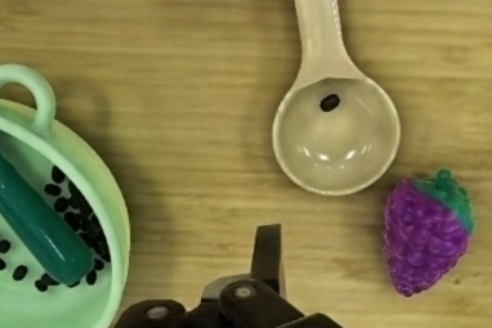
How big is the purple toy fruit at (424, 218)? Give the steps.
Real span ≈ 6.0 cm
Opposite edges: (414, 177), (440, 278)
Span in pixels = √((440 − 414)² + (278 − 177)²) = 104 px
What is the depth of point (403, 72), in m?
0.29
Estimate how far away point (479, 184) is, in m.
0.32
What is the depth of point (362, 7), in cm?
27.3
